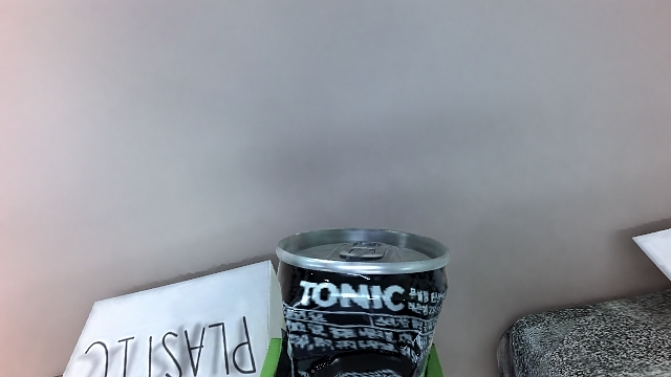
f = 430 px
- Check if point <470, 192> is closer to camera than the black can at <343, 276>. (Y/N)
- N
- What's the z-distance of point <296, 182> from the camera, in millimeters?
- ~303 millimeters
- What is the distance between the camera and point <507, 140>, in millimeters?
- ~290 millimeters
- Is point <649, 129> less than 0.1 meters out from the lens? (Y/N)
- N
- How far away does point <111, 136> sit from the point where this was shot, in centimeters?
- ~31.2 centimeters
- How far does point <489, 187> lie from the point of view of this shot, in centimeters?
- ~29.3 centimeters
